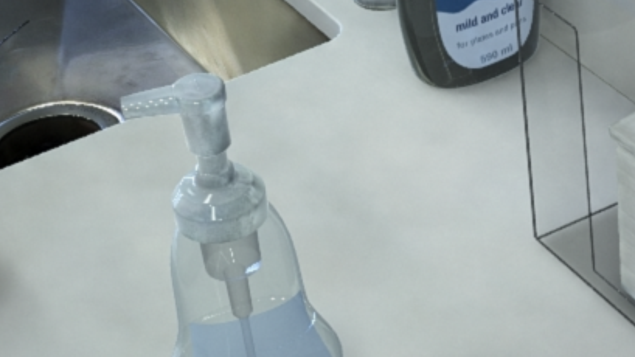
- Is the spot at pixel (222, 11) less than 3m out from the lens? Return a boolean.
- True
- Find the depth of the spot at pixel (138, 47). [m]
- ~1.65m
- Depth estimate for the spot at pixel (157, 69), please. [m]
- ~1.62m
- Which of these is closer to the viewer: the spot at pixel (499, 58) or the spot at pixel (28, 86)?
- The spot at pixel (499, 58)
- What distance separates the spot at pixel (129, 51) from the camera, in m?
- ~1.64m
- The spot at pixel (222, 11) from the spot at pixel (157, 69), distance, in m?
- ~0.13m
